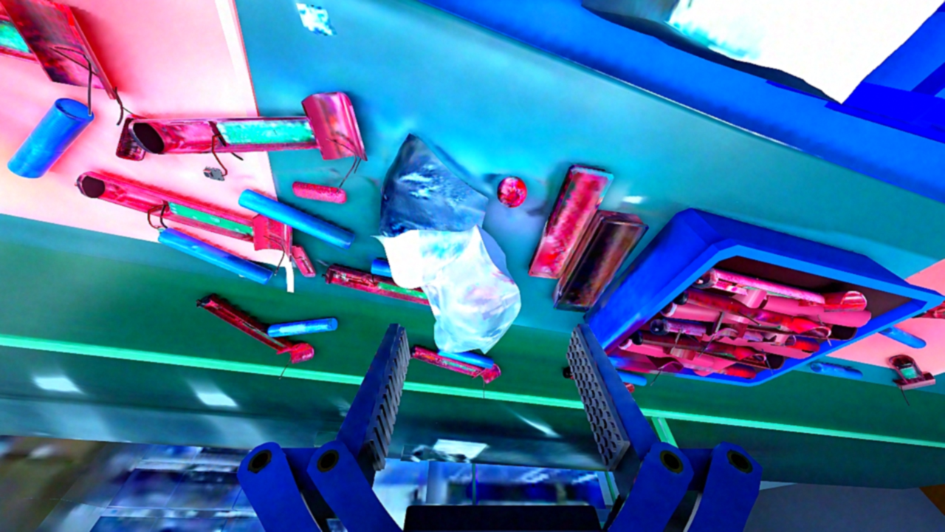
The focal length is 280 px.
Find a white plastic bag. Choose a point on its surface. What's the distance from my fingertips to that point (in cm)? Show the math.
Where the fingertips would meet: at (487, 324), depth ≈ 15.3 cm
White plastic bag: at (468, 314), depth ≈ 37.3 cm
Ahead = object depth - fingertip depth = 37.3 - 15.3 = 22.0 cm
Right of the fingertips ≈ -1.3 cm
Down from the fingertips ≈ 3.3 cm
Total distance = sqrt(ahead^2 + right^2 + down^2) = sqrt(22.0^2 + (-1.3)^2 + 3.3^2) = 22.3 cm
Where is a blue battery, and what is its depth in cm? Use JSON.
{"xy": [46, 150], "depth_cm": 31.1}
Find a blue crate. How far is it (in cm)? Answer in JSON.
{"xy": [737, 315], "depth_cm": 40.3}
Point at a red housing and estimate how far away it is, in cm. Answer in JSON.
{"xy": [23, 38], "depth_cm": 24.6}
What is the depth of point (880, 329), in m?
0.44
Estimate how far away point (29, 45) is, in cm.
24.9
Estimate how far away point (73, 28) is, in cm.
24.1
